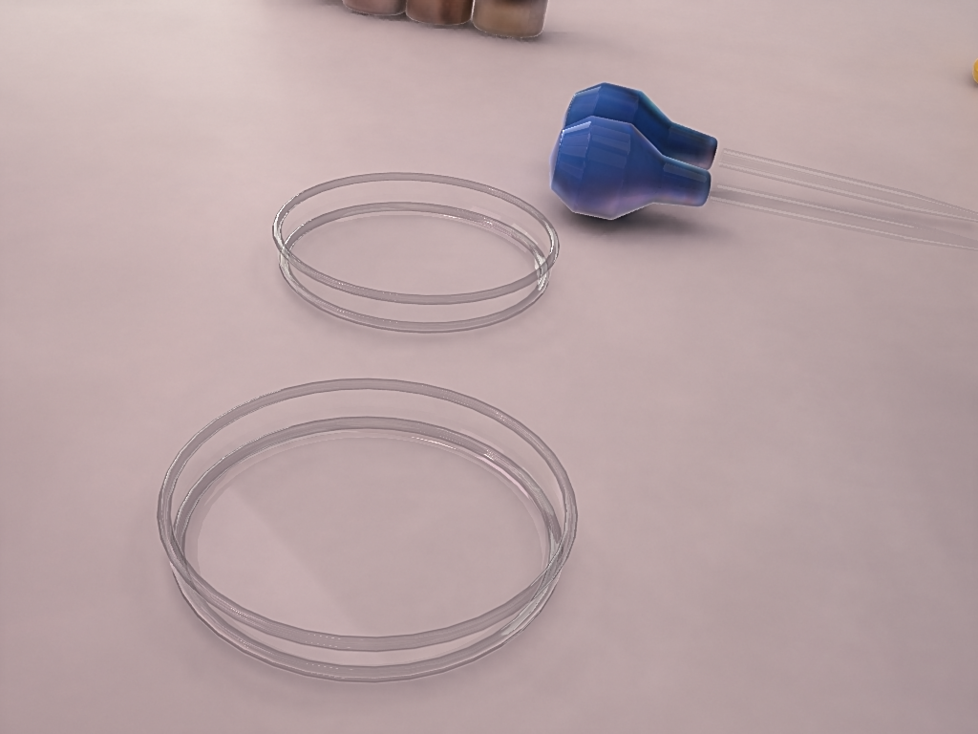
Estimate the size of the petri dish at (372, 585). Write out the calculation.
Actual span ≈ 8.3 cm
Edges: (158, 530), (576, 530)
Span in the image = 576 − 158 = 418 px
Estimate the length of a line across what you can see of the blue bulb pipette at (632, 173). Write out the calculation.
Actual span ≈ 5.5 cm
Edges: (549, 157), (709, 189)
Span in the image = √((709 − 549)² + (189 − 157)²) = 163 px
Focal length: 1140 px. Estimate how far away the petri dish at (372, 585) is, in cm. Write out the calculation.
Distance = focal length × actual span ÷ span in the image = 1140 × 8.3 ÷ 418 = 22.6 cm
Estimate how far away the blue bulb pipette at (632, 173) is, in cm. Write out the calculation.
Distance = focal length × actual span ÷ span in the image = 1140 × 5.5 ÷ 163 = 38.5 cm
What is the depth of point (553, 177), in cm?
38.3
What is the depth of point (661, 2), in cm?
65.3
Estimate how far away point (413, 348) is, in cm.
31.3
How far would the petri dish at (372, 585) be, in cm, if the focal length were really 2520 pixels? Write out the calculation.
Distance = focal length × actual span ÷ span in the image = 2520 × 8.3 ÷ 418 = 50.0 cm
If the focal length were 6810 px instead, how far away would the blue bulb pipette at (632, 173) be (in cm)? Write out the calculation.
Distance = focal length × actual span ÷ span in the image = 6810 × 5.5 ÷ 163 = 229.8 cm
